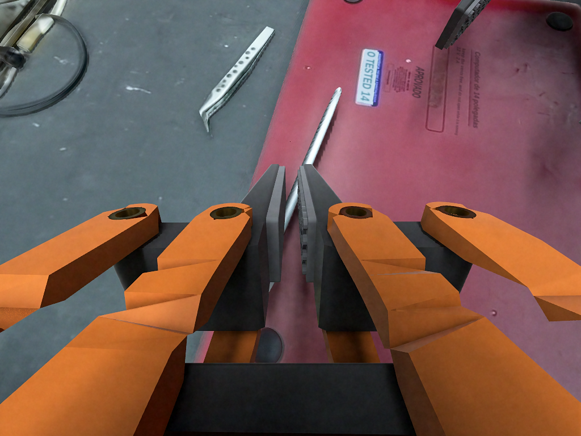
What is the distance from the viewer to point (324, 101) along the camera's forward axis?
0.153m

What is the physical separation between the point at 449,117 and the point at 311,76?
0.101 m

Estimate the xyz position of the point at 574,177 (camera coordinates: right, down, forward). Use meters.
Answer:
(0.176, -0.025, 0.132)

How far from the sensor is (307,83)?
15.9 centimetres

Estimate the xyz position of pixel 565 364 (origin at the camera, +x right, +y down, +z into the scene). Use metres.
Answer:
(0.137, 0.073, 0.106)

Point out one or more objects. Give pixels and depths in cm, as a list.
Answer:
- steel tweezers [244, 66]: 17.8 cm

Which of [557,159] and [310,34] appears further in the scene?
[310,34]

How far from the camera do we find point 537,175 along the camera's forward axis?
13.3 centimetres

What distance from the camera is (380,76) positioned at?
6.22 inches

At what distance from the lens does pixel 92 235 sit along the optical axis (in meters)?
0.033

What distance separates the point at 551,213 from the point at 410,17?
0.177 meters

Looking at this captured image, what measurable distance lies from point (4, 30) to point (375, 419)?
37.2cm

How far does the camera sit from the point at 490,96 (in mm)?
150

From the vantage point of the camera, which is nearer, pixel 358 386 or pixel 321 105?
pixel 358 386

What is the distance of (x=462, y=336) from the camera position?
0.057 ft

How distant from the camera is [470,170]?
136mm

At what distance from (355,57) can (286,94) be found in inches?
2.40

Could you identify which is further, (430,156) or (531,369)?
(430,156)
